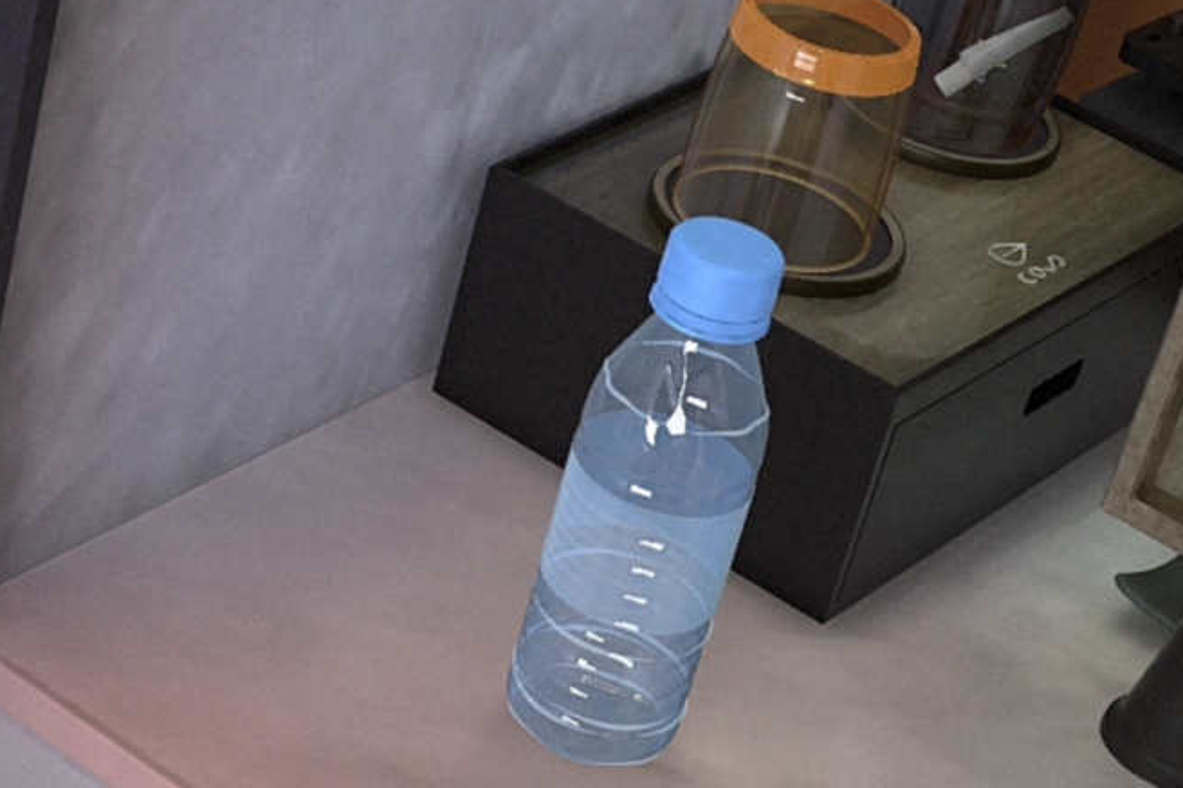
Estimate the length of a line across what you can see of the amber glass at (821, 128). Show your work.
True size ≈ 6.9 cm
Edge pixels: (703, 91), (897, 153)
Apparent size = √((897 − 703)² + (153 − 91)²) = 204 px
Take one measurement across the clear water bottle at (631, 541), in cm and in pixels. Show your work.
True size ≈ 5.5 cm
Edge pixels: (551, 518), (728, 570)
Apparent size = √((728 − 551)² + (570 − 518)²) = 184 px
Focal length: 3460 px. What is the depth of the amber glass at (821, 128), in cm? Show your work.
Distance from the camera = focal length × true size / apparent size = 3460 × 6.9 / 204 = 117.0 cm
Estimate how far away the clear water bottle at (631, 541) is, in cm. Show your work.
Distance from the camera = focal length × true size / apparent size = 3460 × 5.5 / 184 = 103.4 cm
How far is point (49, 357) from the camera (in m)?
1.042
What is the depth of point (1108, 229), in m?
1.278
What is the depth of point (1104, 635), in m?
1.205
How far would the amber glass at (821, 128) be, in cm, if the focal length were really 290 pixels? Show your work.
Distance from the camera = focal length × true size / apparent size = 290 × 6.9 / 204 = 9.8 cm
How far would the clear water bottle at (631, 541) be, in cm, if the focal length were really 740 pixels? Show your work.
Distance from the camera = focal length × true size / apparent size = 740 × 5.5 / 184 = 22.1 cm
